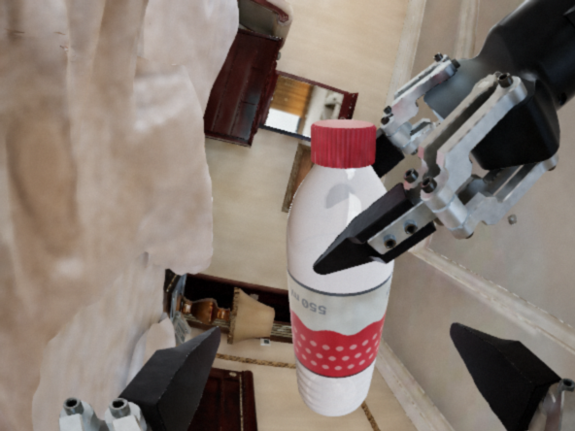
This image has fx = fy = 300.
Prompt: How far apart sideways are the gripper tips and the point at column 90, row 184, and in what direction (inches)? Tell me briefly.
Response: About 8.6 in to the left, I think.

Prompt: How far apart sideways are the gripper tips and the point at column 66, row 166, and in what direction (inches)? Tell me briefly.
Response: About 6.0 in to the left, I think.

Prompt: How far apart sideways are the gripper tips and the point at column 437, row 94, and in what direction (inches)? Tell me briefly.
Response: About 2.0 in to the right, I think.

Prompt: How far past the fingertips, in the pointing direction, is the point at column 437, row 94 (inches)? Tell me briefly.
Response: It's 0.7 in.

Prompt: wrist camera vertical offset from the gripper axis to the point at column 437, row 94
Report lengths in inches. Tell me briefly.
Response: Estimate: 4.2 in up.

